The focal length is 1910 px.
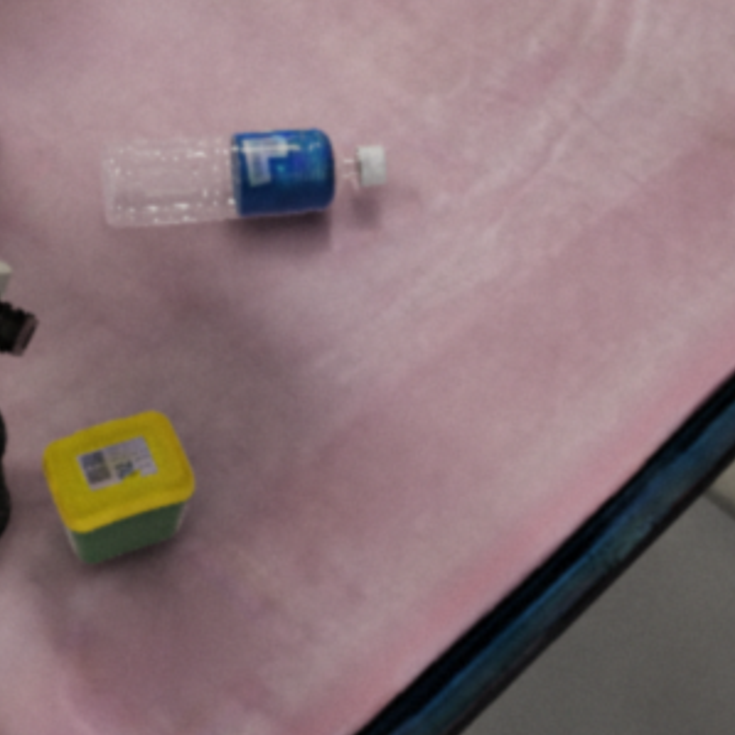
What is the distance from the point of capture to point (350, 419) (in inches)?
53.59

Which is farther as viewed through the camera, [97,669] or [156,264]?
[156,264]

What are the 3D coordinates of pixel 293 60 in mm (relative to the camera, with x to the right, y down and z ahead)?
(-60, -248, 1553)

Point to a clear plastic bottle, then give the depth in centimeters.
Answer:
[151, 190], 139.8 centimeters

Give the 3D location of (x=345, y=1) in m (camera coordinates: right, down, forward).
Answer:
(-0.018, -0.304, 1.595)

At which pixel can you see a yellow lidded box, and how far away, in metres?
(165,519), 1.259 metres

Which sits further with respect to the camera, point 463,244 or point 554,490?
point 463,244

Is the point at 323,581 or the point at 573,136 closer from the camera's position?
the point at 323,581

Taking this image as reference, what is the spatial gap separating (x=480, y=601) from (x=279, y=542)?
0.143 m

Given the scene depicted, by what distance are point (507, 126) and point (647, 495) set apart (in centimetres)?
34.6

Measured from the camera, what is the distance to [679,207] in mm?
1496

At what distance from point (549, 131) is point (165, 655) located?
546 mm

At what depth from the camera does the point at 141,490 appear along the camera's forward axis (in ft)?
4.011

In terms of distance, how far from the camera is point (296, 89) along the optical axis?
1535mm

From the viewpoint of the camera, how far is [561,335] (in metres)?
1.417

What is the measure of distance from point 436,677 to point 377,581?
0.251 ft

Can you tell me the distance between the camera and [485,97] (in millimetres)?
1546

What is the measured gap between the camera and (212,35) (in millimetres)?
1561

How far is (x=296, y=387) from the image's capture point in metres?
1.373
